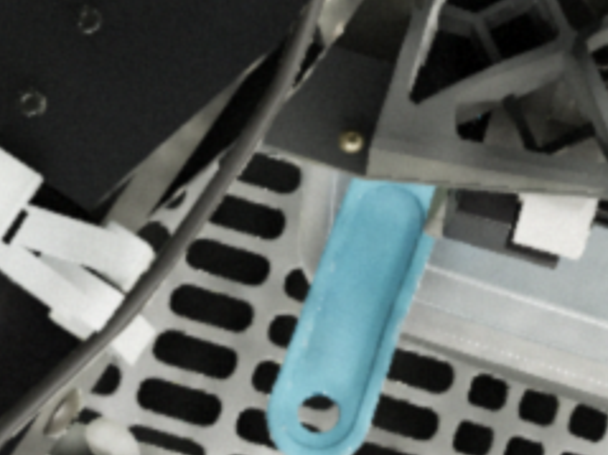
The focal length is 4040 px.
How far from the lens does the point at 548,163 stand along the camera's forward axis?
75.9 cm

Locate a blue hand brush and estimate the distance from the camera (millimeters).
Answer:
(337,362), 1046 millimeters

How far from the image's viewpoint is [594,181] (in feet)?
2.501

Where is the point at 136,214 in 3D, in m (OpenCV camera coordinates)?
(-0.028, -0.002, 0.665)

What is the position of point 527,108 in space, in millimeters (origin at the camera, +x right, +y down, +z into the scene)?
(43, -23, 783)

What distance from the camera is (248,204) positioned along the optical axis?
1156mm

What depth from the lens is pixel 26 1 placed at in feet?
2.120

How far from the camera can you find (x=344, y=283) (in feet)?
3.450

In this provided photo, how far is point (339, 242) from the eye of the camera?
1.053 m

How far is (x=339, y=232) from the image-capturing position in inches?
41.48

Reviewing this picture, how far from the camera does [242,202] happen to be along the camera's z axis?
1.157m
